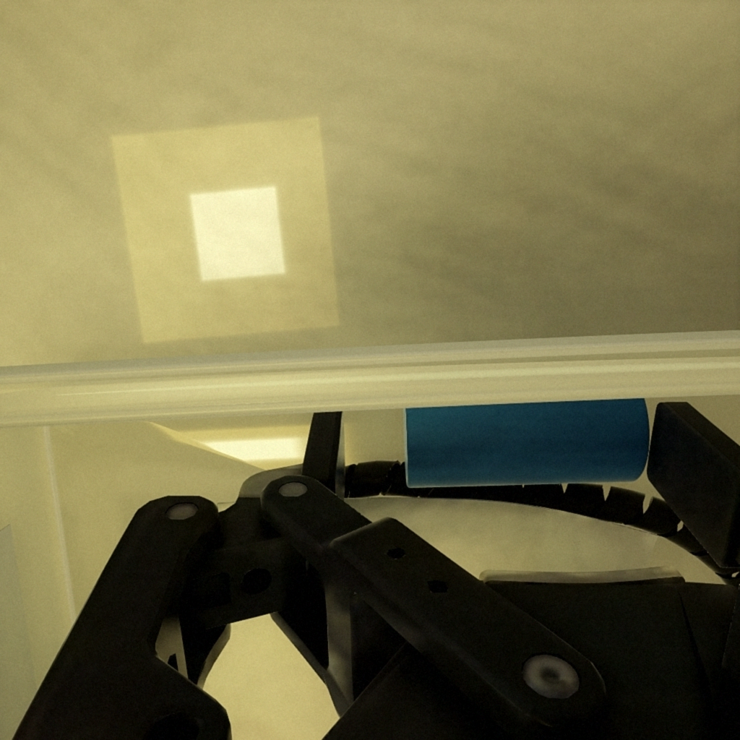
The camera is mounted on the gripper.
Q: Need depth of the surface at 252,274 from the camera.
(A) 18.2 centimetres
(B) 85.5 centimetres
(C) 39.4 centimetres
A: A
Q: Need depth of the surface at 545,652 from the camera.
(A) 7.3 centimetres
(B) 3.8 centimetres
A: A
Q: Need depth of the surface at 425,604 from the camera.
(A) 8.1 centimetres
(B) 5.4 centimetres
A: A
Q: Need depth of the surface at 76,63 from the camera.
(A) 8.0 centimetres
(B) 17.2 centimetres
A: B
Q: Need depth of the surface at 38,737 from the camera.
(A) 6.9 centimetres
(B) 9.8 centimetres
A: A
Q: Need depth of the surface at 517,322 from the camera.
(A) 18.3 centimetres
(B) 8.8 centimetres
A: A
